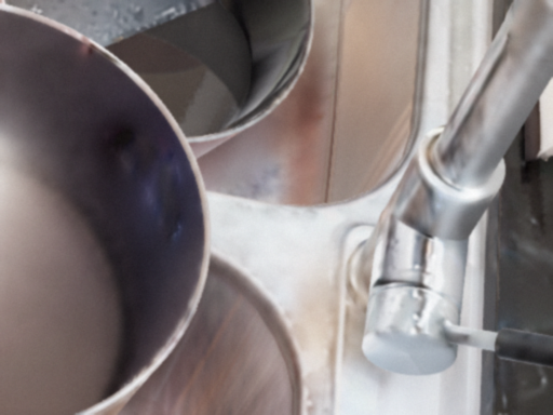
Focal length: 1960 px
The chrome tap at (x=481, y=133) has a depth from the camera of 32.3 in.
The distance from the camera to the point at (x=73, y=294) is 32.4 in.
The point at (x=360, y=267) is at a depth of 36.8 in.
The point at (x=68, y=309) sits 32.2 in from the camera.
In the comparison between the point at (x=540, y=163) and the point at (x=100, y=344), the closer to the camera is the point at (x=100, y=344).
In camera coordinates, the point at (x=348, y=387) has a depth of 36.0 in.
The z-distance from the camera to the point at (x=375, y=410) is 35.9 in.
